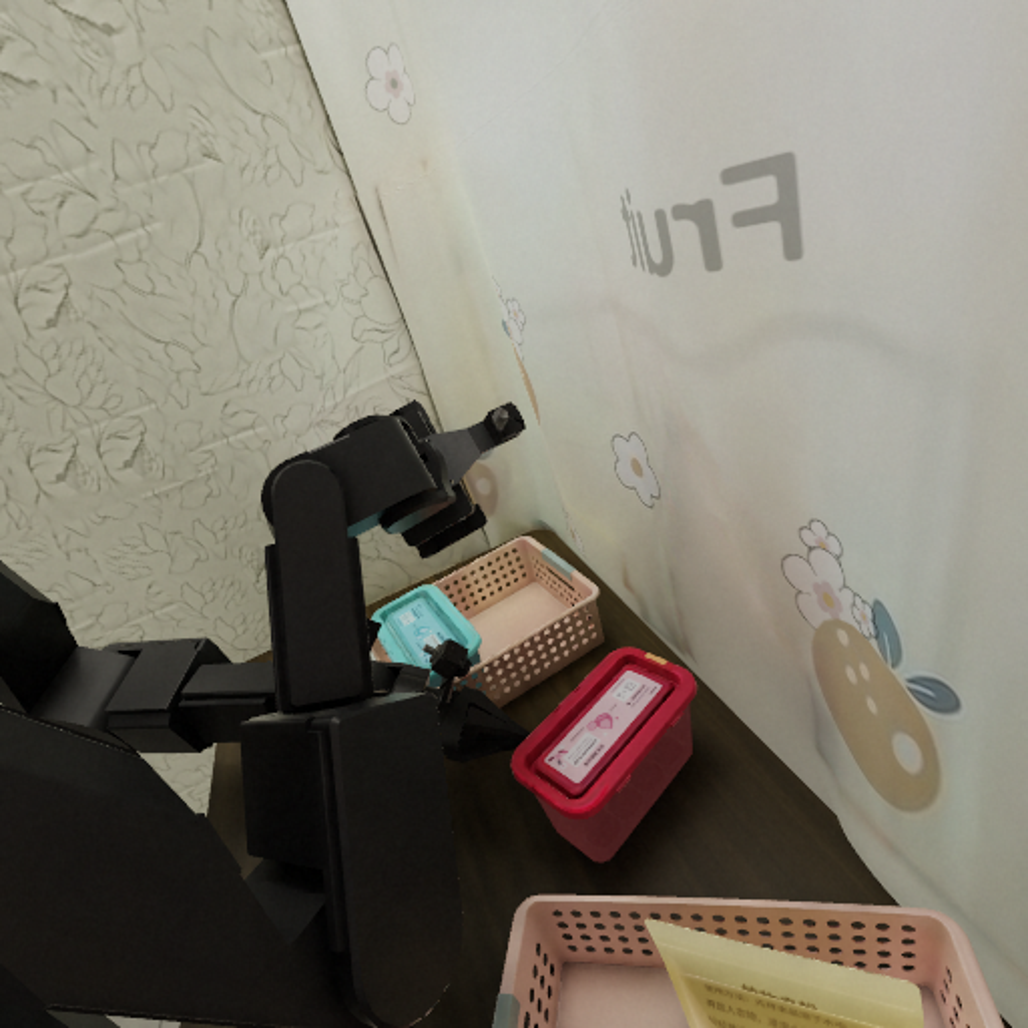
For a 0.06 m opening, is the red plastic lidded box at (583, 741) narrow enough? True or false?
false
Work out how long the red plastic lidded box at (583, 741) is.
0.188 m
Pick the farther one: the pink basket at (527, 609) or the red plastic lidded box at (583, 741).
the pink basket
